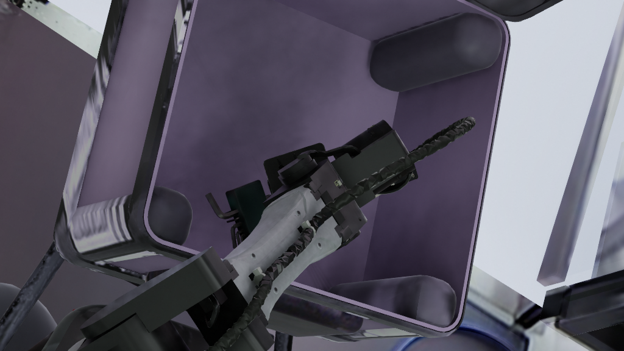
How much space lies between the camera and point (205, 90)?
170.8 cm

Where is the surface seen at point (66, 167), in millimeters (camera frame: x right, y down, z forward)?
(-420, -13, 2630)

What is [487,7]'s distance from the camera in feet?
5.53

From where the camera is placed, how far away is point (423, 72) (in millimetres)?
1752

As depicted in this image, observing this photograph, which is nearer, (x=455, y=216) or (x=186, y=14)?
(x=186, y=14)

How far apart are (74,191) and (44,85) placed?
43.57 inches

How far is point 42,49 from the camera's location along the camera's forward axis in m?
2.66

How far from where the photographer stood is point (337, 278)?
1769 millimetres

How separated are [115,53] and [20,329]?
56.8 cm

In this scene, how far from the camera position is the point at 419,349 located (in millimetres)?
2960

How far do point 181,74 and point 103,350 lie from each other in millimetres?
566

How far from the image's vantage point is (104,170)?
5.060ft

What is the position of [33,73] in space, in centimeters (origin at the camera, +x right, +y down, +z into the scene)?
(-48.0, -17.6, 264.1)

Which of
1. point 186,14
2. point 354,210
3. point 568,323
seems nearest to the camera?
point 354,210

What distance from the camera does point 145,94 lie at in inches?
59.74

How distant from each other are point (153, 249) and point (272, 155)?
1.089 ft

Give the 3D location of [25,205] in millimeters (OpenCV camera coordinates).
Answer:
(-480, 50, 2567)

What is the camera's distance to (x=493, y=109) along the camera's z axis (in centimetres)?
167.9

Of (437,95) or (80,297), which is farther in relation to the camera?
(80,297)

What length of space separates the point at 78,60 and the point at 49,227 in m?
0.31

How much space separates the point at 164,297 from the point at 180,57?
1.198 ft

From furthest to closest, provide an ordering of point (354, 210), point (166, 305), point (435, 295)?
point (435, 295), point (354, 210), point (166, 305)

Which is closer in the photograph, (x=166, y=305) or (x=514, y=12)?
(x=166, y=305)
